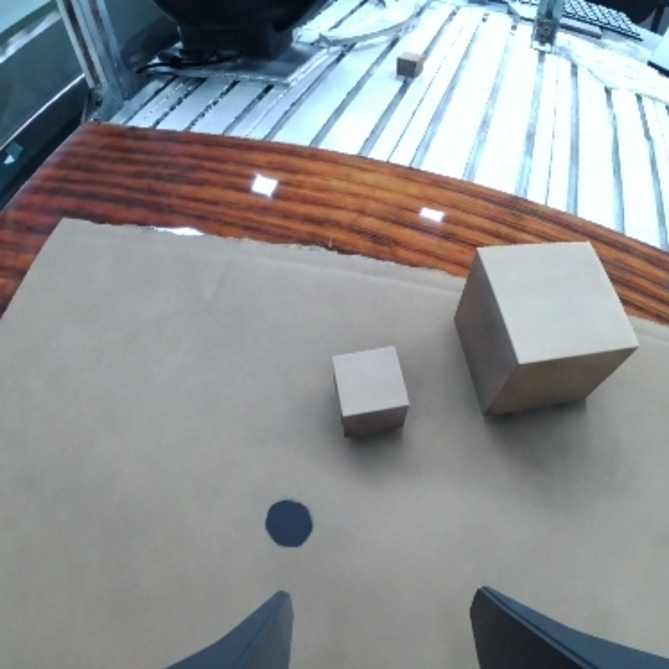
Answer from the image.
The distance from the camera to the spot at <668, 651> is 145 mm.
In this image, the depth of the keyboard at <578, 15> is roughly 521 mm.
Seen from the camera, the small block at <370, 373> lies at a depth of 199 mm.
